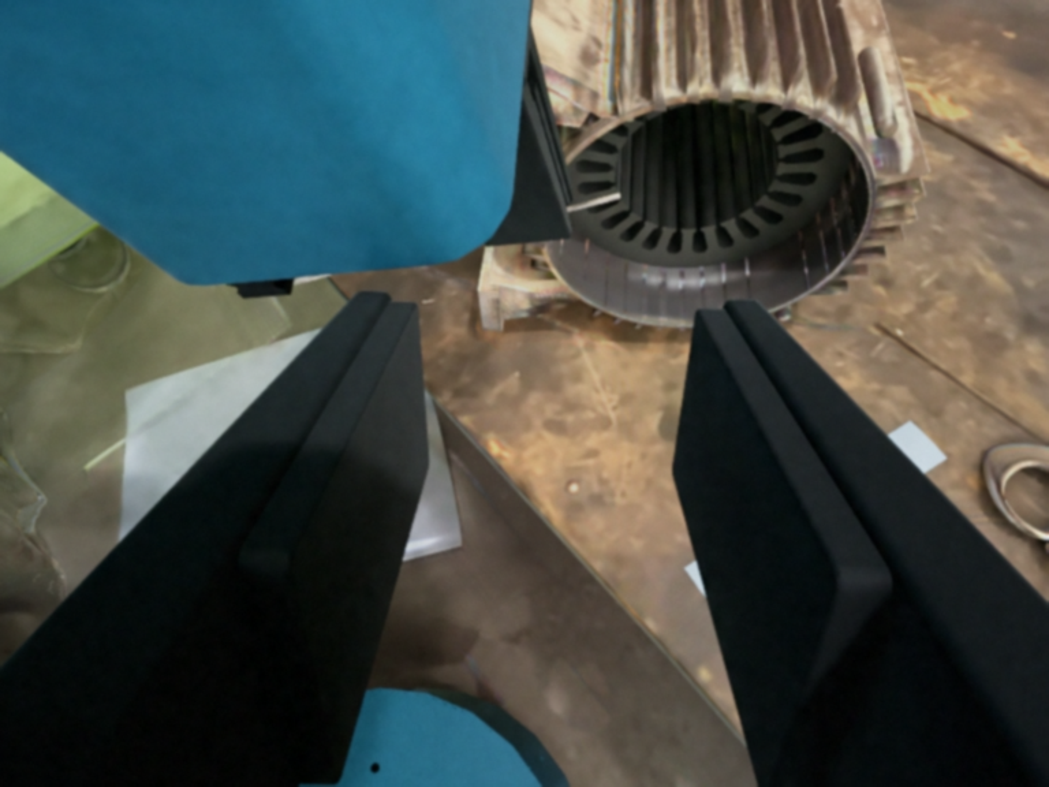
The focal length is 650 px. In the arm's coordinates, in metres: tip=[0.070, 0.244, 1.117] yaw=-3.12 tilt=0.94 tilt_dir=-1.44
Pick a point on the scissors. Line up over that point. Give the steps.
Scissors: at (997, 472)
Going straight down, the gripper lands at: (629, 667)
Gap right in the image: about 0.176 m
Gap up in the image: about 0.064 m
Image right, in the arm's axes = (cos(yaw), sin(yaw)) = (cos(-3.12), sin(-3.12)) = (-1.000, -0.022)
Image up, in the arm's axes = (-sin(yaw), cos(yaw)) = (0.022, -1.000)
Move = gap right * image right + gap up * image up = 0.176 * (-1.000, -0.022) + 0.064 * (0.022, -1.000) = (-0.175, -0.068) m
Goal = tip + move = (0.070, 0.244) + (-0.175, -0.068) = (-0.105, 0.176) m
Length of the move = sqrt((-0.175)^2 + (-0.068)^2) = 0.188 m
Already lined up (within 0.02 m)? 0.188 >= 0.02, so no
